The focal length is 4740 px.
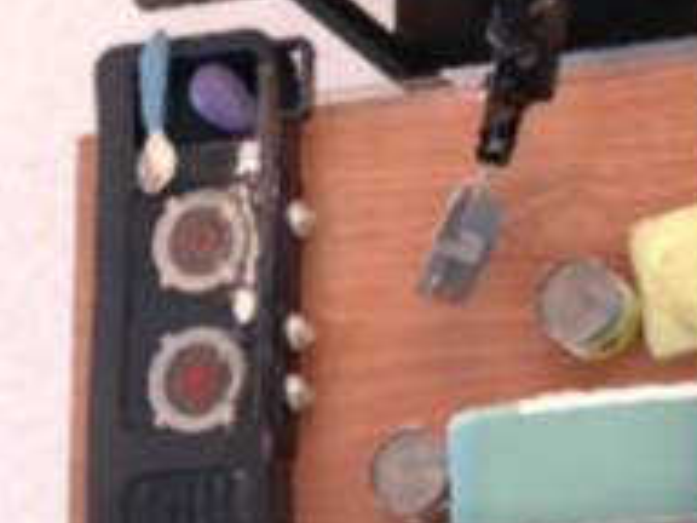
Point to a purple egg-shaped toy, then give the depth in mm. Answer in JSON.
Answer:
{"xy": [226, 88], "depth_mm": 3687}

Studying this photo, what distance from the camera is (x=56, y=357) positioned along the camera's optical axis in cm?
453.1

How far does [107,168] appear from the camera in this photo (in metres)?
3.718

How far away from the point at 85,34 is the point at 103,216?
0.932 meters

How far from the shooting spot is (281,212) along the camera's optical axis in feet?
11.991

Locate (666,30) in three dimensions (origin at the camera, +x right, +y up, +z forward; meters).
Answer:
(0.280, 0.203, 4.174)

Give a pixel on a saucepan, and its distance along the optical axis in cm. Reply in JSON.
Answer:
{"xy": [462, 230], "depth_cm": 348.8}

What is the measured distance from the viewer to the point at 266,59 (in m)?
3.688

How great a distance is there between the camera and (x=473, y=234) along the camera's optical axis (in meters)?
3.490

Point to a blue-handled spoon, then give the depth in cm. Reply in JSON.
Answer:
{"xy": [154, 59], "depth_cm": 370.7}

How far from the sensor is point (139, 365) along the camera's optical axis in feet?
12.015

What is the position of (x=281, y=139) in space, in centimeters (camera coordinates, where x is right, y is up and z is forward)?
(-5.2, 9.4, 367.1)

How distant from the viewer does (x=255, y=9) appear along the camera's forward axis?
455.1 centimetres

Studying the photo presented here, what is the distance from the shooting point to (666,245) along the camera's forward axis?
3.550 m

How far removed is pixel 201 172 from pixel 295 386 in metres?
0.195
